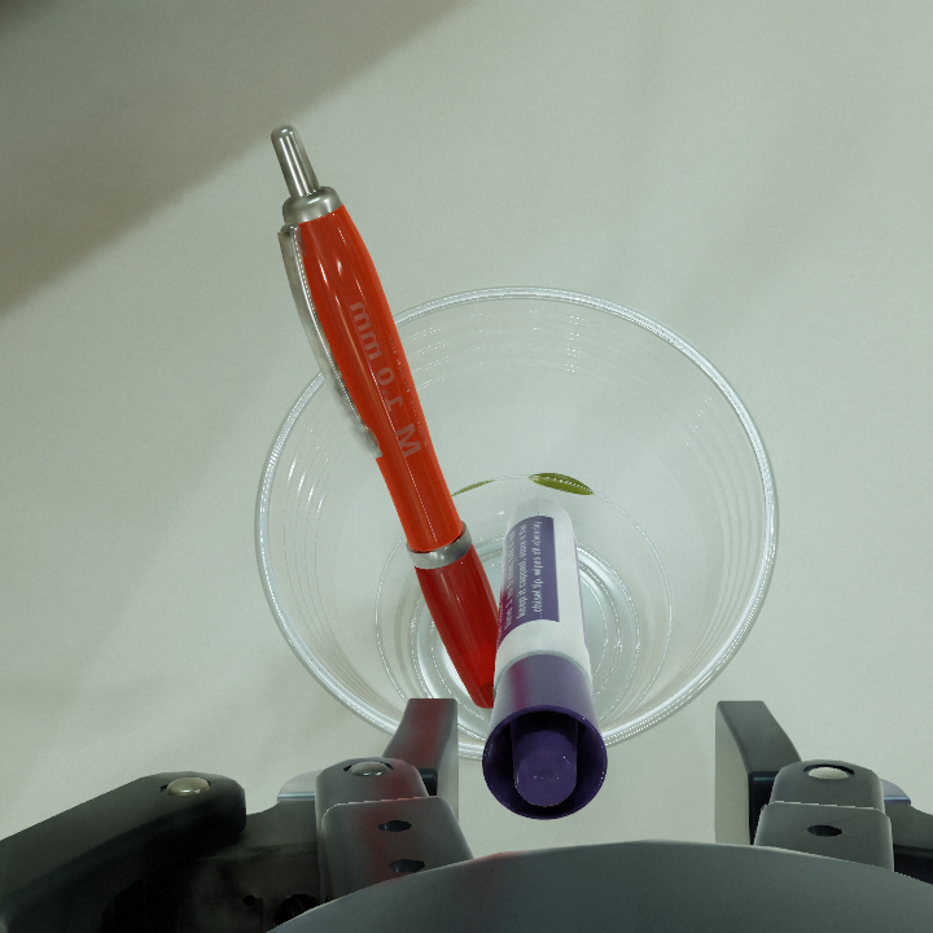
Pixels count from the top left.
Question: Must the jaws be moved left so they line up with the red pen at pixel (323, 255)? (yes/no)
Answer: Yes.

Question: Must the jaws be moved left so they line up with the spot at pixel (30, 814)? (yes/no)
Answer: Yes.

Question: Must the jaws be moved left so they line up with the spot at pixel (205, 325)? (yes/no)
Answer: Yes.

Question: Estimate the camera's range to the marker located at (557, 625). [centimeters]
Answer: 21.5cm.

Question: side-to-side offset of the marker located at (557, 625) from fingertips
[centimeters]
Answer: Left 0.5cm.

Question: How much more must the gripper move forward for its fingers to be level with the red pen (centimeters)?
Answer: 3.7cm.

Question: wrist camera vertical offset from the tool axis to the spot at pixel (30, 814)
[centimeters]
Answer: Down 3.6cm.

